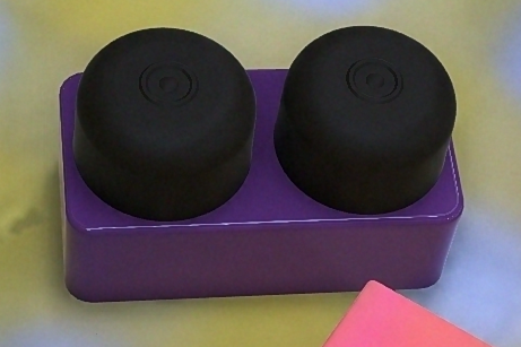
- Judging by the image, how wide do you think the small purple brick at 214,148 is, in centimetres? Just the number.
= 3.8
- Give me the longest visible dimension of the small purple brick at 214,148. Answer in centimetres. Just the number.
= 6.3
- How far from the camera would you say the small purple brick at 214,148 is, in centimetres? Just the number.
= 28.1
